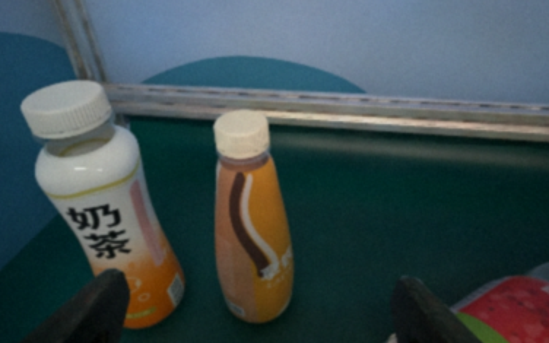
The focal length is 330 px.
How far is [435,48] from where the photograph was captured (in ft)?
1.165

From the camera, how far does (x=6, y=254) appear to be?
367mm

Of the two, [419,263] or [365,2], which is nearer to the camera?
[419,263]

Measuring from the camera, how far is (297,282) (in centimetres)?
28.8

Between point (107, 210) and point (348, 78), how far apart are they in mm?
303

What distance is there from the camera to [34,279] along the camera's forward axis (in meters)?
0.297

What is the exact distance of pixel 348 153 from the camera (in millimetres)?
413

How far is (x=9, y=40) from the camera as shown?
33.7 centimetres

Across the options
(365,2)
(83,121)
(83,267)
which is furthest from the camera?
(365,2)

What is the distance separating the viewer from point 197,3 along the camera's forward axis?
36.8cm

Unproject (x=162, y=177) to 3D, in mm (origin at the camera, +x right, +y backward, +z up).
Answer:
(-137, -407, -6)

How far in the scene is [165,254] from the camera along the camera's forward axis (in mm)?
247

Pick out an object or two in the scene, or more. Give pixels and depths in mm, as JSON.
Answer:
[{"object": "plastic coffee bottle", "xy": [254, 225], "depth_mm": 201}]

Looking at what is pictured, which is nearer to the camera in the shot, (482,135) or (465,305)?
(465,305)

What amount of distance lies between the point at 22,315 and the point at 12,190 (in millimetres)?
159

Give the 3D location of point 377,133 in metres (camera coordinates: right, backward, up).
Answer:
(0.123, -0.403, 0.047)

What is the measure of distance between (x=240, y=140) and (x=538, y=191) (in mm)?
358

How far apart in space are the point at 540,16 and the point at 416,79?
121 millimetres
